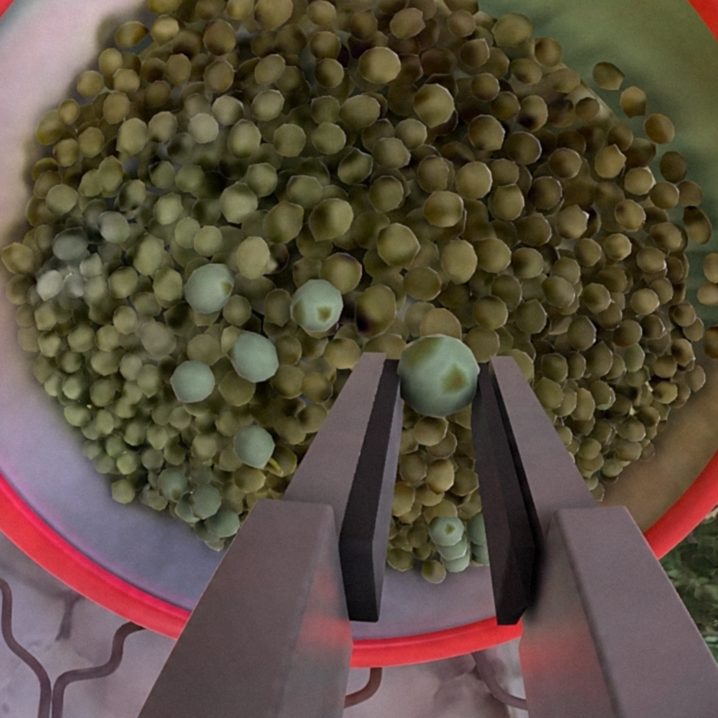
How far are the spot at pixel (335, 231) and the small green oval ball near (247, 443) from each other?
Answer:
~73 mm
How far away from the viewer does the small green oval ball near (247, 443) sit?
Answer:
~144 mm
Tell me the distance from the viewpoint to the small round green ball near (448, 374).
Answer:
~66 mm
How far does the spot at pixel (465, 217) lie from the point of view of this shot?
Answer:
~125 mm
